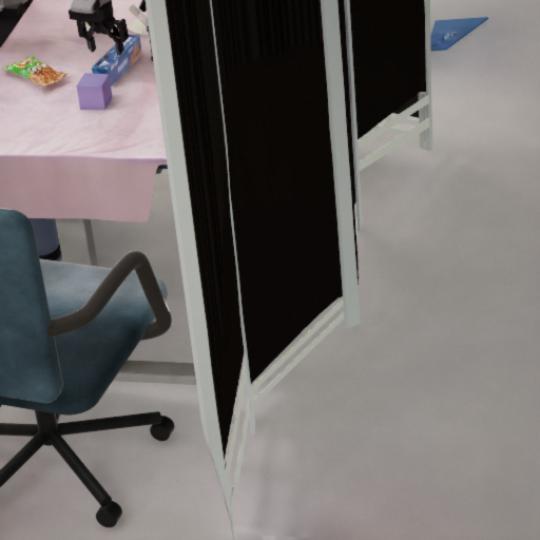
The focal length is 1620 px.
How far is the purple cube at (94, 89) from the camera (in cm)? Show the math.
Physical size ~ 9.5 cm
Edge pixels: (93, 109), (95, 73)
Size in the image = sqrt((95 - 93)**2 + (109 - 73)**2) = 36 px
Distance = focal length * physical size / size in the image = 1620 * 9.5 / 36 = 427.5 cm
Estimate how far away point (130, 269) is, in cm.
373.2
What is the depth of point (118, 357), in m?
3.849
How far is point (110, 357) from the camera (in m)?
3.830
